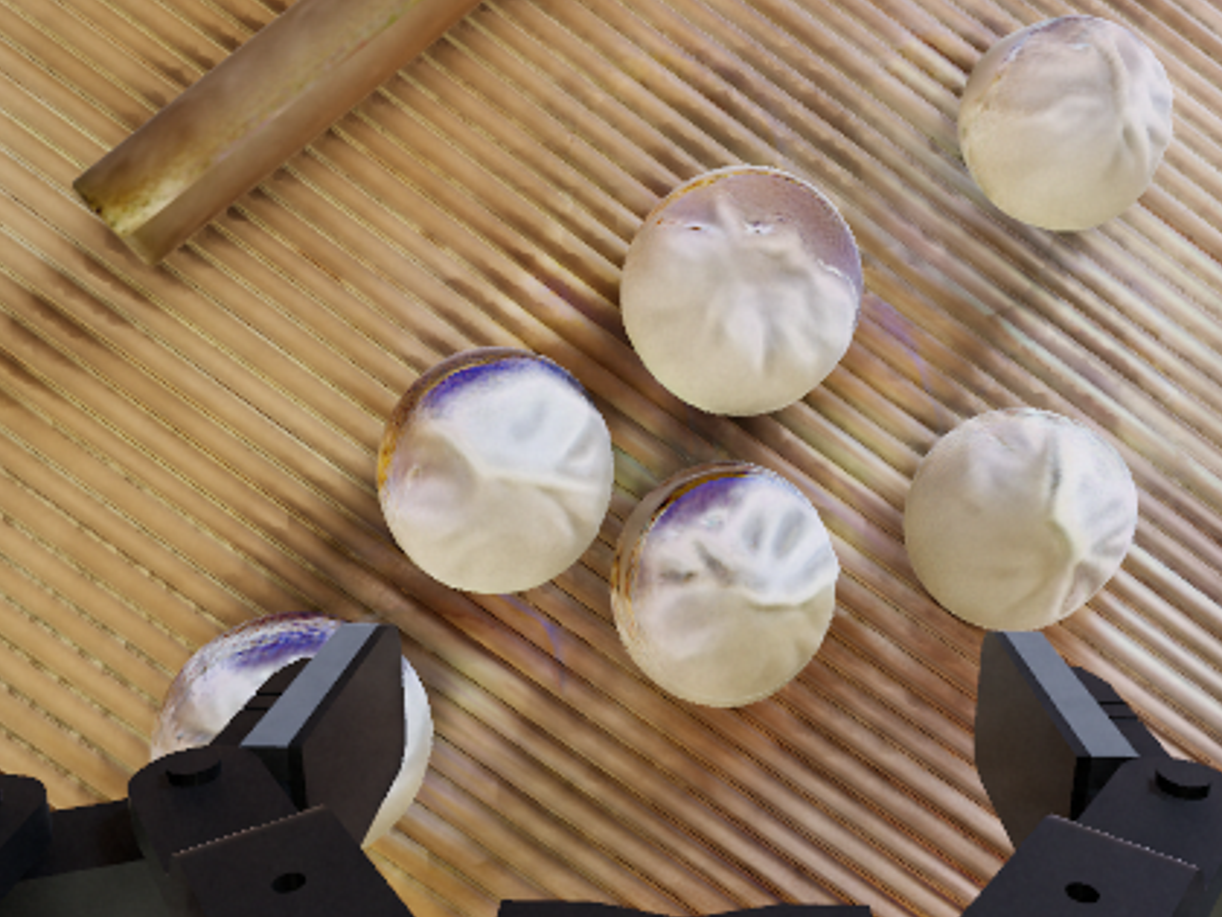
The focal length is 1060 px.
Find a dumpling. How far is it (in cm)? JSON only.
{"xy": [1075, 141], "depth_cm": 29.1}
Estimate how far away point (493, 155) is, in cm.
30.8
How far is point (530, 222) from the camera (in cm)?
30.7
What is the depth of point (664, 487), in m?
0.284
